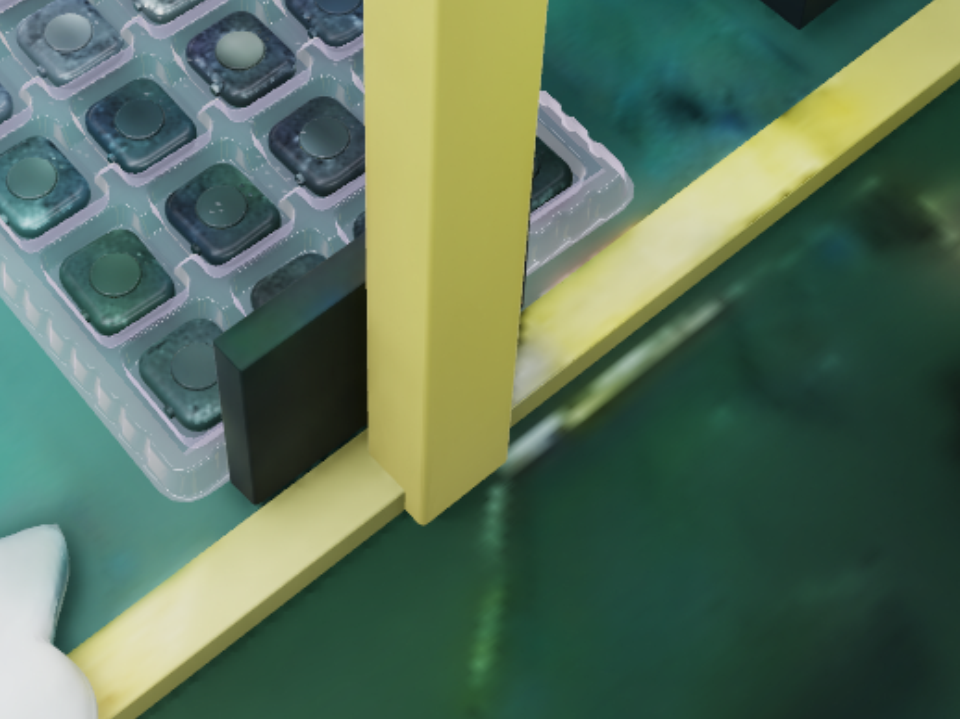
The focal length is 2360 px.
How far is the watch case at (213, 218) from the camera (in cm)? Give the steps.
Actual span ≈ 3.9 cm
Edge pixels: (183, 238), (257, 189)
Span in pixels = √((257 − 183)² + (238 − 189)²) = 89 px
Distance from the camera = focal length × actual span / span in pixels = 2360 × 3.9 / 89 = 103.4 cm
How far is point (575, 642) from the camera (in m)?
0.924
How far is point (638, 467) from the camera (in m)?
0.967
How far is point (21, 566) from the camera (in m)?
0.923
